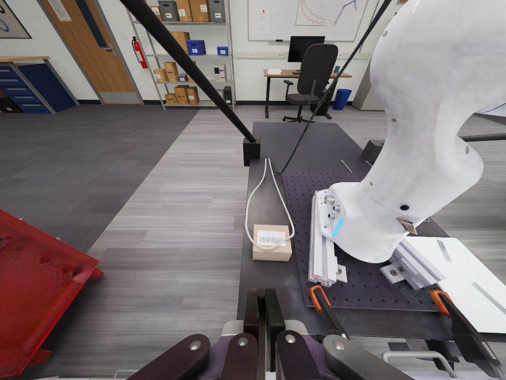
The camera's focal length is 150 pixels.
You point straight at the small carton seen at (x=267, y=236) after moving 0.030 m right and 0.000 m up.
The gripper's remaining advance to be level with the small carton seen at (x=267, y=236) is 0.269 m.
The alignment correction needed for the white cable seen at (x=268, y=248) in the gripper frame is 0.030 m right and 0.022 m down.
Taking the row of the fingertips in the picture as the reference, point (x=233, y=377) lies below it.
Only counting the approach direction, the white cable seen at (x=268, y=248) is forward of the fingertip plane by 0.246 m.
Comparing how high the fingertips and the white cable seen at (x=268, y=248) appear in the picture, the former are lower.
